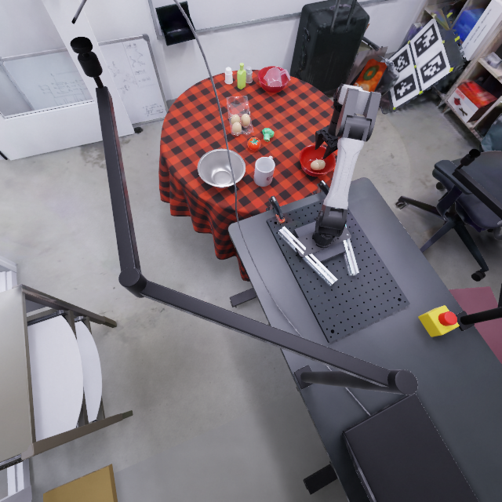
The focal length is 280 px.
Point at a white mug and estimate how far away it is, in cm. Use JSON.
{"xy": [261, 167], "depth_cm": 123.3}
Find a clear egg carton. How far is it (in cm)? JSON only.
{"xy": [238, 109], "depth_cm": 139.5}
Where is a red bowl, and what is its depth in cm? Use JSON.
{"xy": [284, 78], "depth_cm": 148.7}
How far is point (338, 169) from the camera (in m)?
0.814
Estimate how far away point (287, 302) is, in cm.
90.4
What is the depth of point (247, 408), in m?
1.537
